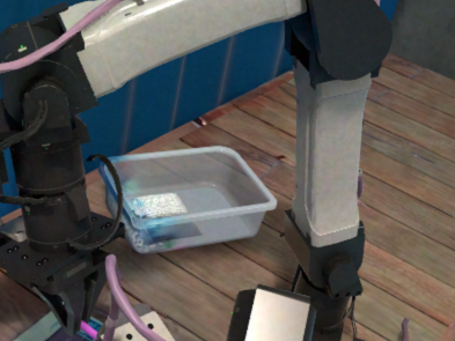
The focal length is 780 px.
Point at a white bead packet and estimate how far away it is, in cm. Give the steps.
Pixel: (154, 206)
Opposite edges: (135, 209), (181, 202)
Size in pixels = √((181 - 135)² + (209 - 202)²) = 47 px
Real size ≈ 6.5 cm
Distance = focal length · real size / size in pixels = 780 · 6.5 / 47 = 107.9 cm
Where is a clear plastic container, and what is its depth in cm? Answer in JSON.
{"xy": [208, 180], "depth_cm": 113.7}
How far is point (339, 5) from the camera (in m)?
0.597
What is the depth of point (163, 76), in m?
1.177
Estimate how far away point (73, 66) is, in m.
0.568
